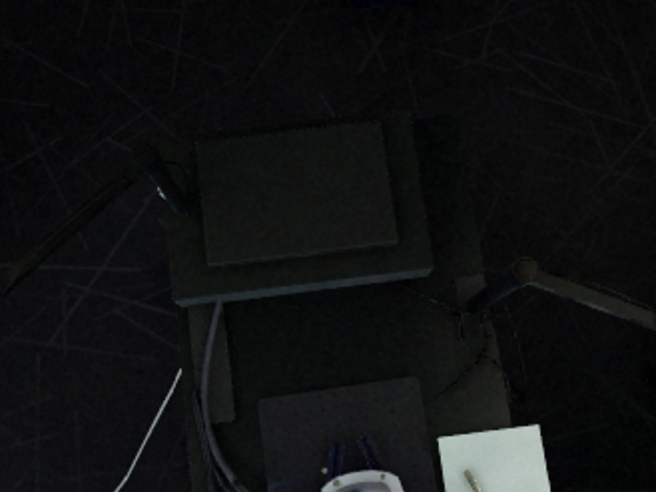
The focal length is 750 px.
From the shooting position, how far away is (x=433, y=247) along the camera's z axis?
1471mm

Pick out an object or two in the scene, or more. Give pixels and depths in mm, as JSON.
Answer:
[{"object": "dark grey rectangular box", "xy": [286, 178], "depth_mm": 1389}, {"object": "small white board", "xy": [505, 477], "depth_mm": 1364}]

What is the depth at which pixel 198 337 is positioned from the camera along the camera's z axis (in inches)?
55.69

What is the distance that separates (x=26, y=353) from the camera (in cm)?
230.8

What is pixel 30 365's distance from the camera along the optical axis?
7.547 ft

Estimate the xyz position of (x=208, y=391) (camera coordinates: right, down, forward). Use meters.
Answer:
(-0.221, 0.270, 1.393)

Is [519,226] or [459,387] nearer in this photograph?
[459,387]

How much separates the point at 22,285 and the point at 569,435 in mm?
1745

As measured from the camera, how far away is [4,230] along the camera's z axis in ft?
7.851

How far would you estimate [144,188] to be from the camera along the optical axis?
95.49 inches

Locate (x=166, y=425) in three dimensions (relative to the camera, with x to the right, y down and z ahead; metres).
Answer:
(-0.486, 0.541, 2.263)

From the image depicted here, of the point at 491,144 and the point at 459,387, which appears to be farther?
the point at 491,144

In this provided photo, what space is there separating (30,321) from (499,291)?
1659 millimetres

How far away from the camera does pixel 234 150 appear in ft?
4.598

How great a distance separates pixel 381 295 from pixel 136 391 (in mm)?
1134

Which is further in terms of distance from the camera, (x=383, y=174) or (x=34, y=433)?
(x=34, y=433)

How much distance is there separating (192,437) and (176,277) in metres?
0.299

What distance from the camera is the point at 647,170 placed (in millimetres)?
2447
